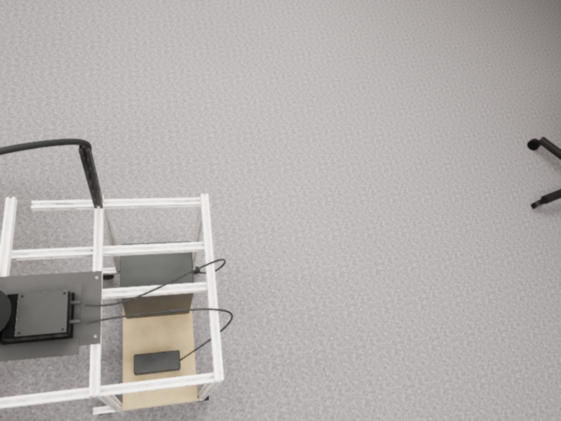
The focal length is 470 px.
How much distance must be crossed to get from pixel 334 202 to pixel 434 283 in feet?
1.77

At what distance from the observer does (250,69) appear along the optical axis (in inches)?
88.03

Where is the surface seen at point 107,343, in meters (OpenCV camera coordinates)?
(-0.580, 0.443, 1.565)

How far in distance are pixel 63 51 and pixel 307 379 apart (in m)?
1.70

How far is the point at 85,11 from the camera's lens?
7.102ft

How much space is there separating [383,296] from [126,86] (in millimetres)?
1401

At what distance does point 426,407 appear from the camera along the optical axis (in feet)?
5.62

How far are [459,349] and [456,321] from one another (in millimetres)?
110

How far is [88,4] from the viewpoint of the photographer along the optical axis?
2.19 metres

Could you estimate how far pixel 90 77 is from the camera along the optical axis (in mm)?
2011

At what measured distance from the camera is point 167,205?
1.20 metres

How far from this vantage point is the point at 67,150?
1.84m

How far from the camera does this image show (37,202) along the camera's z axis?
112.4 centimetres

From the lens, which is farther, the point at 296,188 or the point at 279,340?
the point at 296,188

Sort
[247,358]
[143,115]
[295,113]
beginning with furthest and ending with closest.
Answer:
1. [295,113]
2. [143,115]
3. [247,358]

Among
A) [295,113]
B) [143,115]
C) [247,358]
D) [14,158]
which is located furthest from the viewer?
[295,113]

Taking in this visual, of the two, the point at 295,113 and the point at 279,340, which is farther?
the point at 295,113

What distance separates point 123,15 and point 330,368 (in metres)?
1.82

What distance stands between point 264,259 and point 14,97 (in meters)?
1.20

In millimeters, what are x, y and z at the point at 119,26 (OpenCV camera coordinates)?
(-746, -851, 2170)

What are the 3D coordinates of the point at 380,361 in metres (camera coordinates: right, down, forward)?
(0.373, 0.564, 1.750)

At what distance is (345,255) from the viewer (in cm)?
191.3
